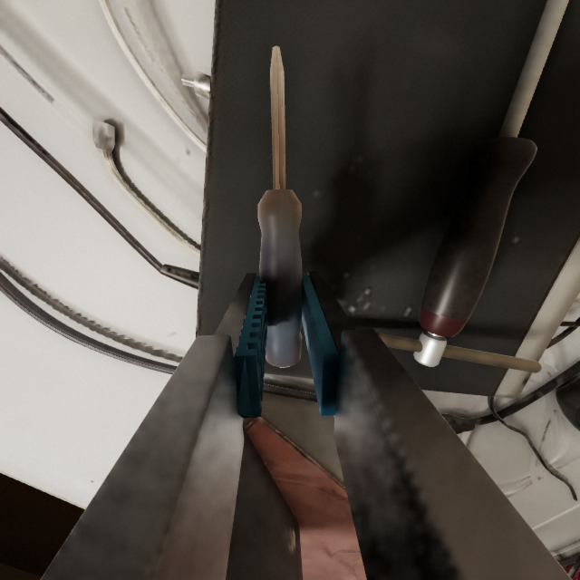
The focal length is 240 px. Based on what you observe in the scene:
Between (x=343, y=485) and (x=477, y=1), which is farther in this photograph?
(x=343, y=485)

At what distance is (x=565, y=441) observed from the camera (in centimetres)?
24.6

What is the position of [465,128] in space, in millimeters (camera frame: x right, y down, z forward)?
(74, -69, 101)

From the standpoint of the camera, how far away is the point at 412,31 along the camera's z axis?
90 mm

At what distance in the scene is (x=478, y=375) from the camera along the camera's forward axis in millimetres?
142

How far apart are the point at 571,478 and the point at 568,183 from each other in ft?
1.174

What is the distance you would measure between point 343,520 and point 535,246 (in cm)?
32.5

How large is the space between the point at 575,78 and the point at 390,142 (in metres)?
0.076

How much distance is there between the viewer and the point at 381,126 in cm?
9.9

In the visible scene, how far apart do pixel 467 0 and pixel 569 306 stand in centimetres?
15.3

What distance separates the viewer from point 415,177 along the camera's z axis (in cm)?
10.6

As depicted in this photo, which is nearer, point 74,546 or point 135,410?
point 74,546

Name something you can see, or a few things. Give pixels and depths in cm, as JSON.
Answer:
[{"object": "white cable", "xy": [101, 128], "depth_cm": 13.0}, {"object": "small screwdriver", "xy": [286, 345], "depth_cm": 8.6}, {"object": "black handled screwdriver", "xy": [497, 163], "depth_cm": 8.7}]

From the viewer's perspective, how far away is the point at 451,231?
0.101 metres

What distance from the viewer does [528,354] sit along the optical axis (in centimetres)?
14.1

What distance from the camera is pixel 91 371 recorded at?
7.50 inches

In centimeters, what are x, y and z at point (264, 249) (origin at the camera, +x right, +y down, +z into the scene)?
(-0.8, -1.3, 7.8)

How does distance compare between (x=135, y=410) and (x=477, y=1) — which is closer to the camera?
(x=477, y=1)
